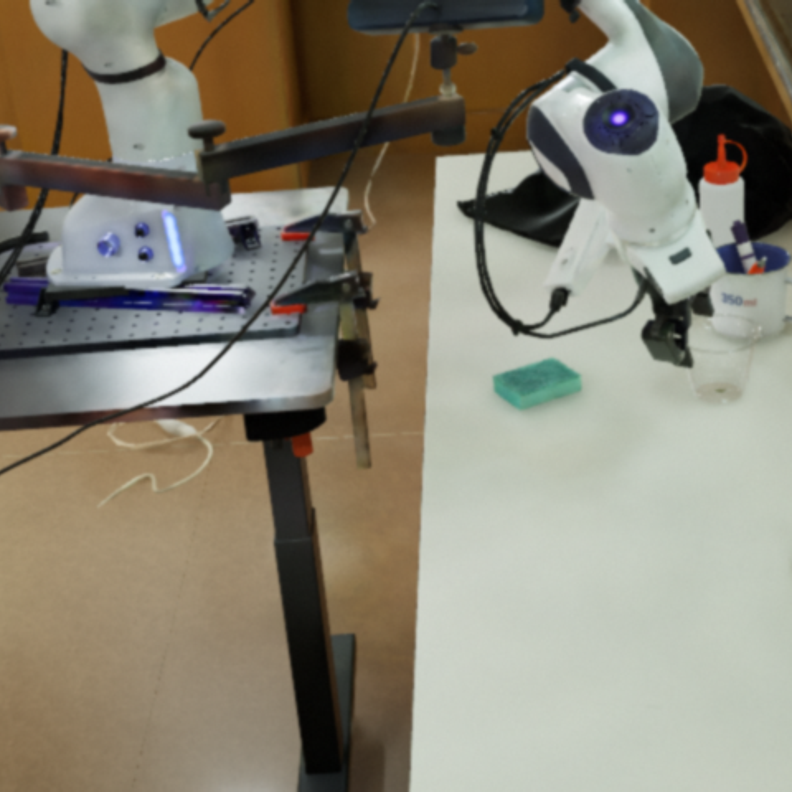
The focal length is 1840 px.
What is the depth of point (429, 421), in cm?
203.4
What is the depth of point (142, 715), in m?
2.868
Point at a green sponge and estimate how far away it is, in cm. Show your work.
Position in the image: (515, 391)
Endpoints: (498, 395), (577, 371)
Size in pixels = sqrt((577 - 498)**2 + (395 - 371)**2) = 83 px
Real size ~ 9.3 cm
Distance from the camera = focal length * real size / size in pixels = 1840 * 9.3 / 83 = 206.2 cm
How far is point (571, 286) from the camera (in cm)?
179.6
